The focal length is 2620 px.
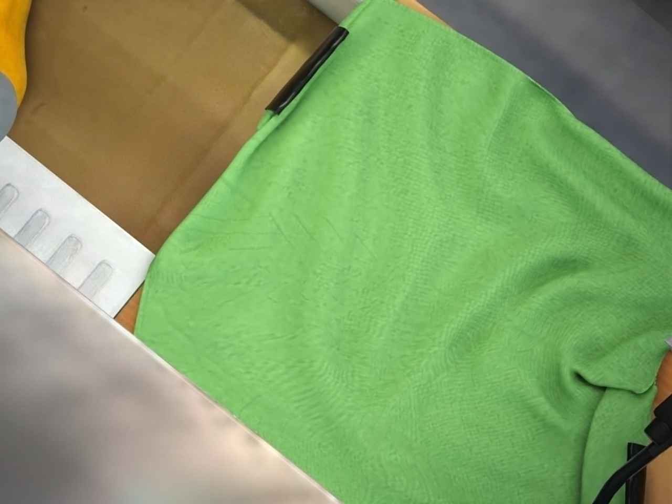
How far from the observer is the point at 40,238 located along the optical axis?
1.150m

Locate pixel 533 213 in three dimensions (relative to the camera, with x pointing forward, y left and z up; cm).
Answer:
(114.8, -8.6, 1.7)

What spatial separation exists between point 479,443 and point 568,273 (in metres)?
0.085

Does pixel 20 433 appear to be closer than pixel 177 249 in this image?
Yes

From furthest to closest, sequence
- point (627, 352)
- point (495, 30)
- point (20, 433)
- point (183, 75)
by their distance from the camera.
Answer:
point (495, 30) > point (183, 75) > point (627, 352) > point (20, 433)

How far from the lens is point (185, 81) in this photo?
125.6 centimetres

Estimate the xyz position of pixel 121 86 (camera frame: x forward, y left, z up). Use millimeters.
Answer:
(1259, 103, 79)

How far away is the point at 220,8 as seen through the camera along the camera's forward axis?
125.7 cm

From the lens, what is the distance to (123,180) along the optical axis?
1256 mm

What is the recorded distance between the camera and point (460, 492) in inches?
44.34

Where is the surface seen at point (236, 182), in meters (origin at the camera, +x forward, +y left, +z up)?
(1.149, 0.044, 0.030)

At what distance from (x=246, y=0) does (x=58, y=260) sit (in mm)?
180

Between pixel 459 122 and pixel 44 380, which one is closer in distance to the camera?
pixel 44 380

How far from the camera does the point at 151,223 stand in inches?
49.26

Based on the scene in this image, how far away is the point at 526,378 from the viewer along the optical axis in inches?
44.52

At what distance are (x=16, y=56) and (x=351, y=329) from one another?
228 mm

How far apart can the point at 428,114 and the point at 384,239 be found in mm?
59

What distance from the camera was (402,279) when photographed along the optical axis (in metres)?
1.139

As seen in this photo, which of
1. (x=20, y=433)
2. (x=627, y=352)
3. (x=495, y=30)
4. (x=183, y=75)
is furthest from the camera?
(x=495, y=30)

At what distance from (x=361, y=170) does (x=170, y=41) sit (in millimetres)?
155

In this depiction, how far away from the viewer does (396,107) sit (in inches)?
45.52

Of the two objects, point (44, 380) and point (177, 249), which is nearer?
point (44, 380)

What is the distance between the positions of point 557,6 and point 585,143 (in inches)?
24.61
